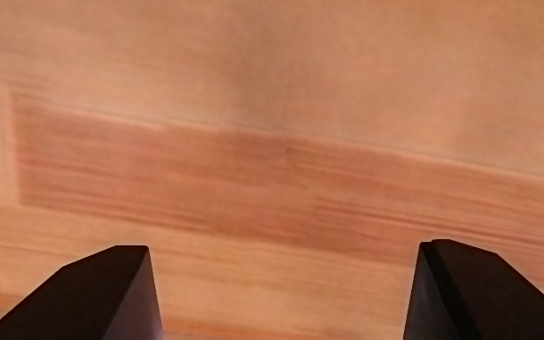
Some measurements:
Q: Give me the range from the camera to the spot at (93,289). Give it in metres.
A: 0.066 m
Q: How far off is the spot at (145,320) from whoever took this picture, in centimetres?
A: 7.5 cm
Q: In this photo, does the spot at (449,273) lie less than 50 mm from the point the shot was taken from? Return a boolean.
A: false
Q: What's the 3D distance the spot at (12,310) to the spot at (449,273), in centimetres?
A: 5.9 cm
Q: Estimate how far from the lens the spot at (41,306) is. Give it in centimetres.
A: 6.3 cm
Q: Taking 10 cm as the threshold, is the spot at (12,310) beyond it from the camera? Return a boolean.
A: false
